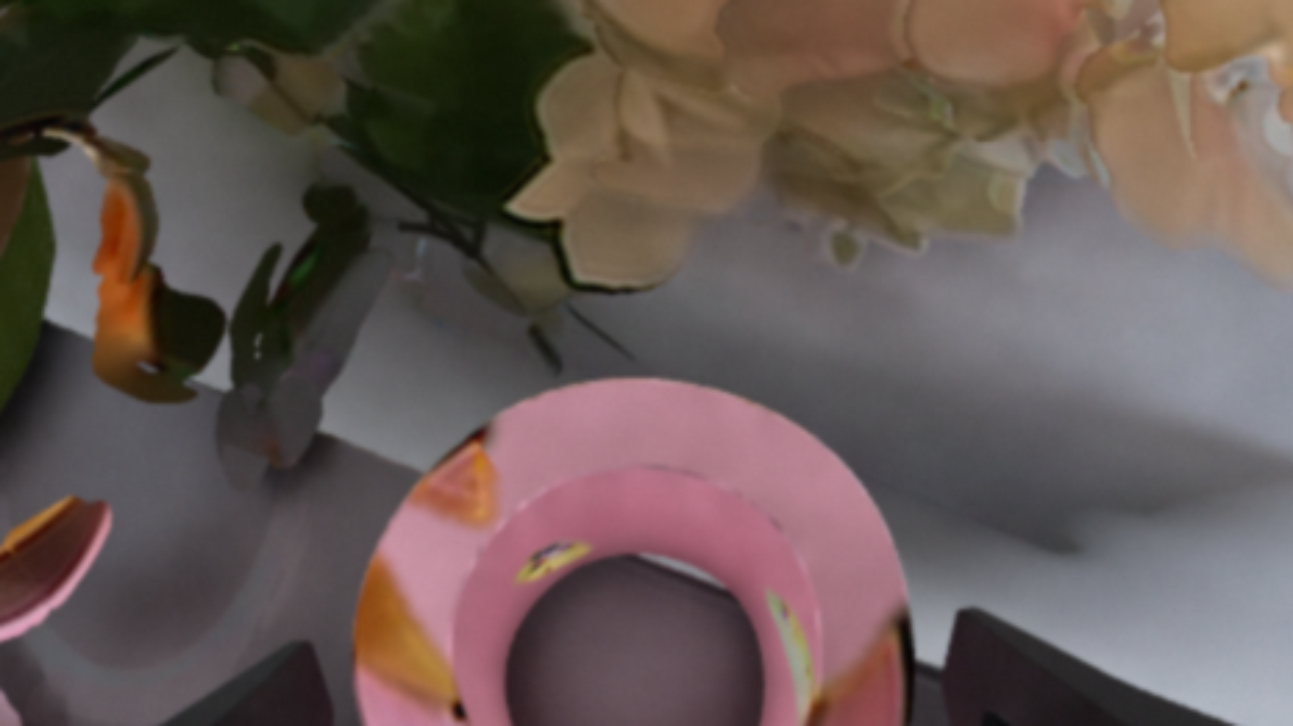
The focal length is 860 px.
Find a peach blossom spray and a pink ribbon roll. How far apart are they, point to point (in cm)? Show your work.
Peach blossom spray: pixel (1283, 20), depth: about 5.9 cm
Pink ribbon roll: pixel (443, 616), depth: about 10.7 cm
Gap across the image: about 11.0 cm
Depth gap = 10.7 - 5.9 = 4.8 cm
Total distance = sqrt(gap across the image^2 + depth gap^2) = sqrt(11.0^2 + 4.8^2) = 12.0 cm
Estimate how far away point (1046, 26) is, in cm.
8.3
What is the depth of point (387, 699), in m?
0.103
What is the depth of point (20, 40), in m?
0.132
